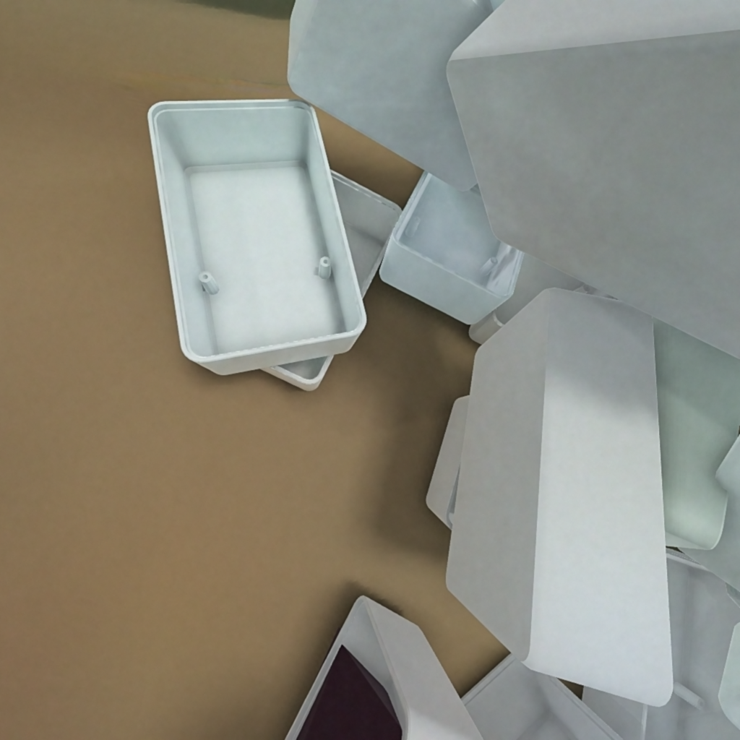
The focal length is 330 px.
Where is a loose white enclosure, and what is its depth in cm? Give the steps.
Location: (279, 299)
Edges: (239, 100), (278, 364)
Size in pixels = sqrt((278 - 239)^2 + (364 - 100)^2) = 267 px
Physical size: about 9.3 cm
Distance = focal length * physical size / size in pixels = 330 * 9.3 / 267 = 11.5 cm
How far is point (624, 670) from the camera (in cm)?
6.2
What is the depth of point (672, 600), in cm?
15.6
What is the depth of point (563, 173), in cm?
6.6
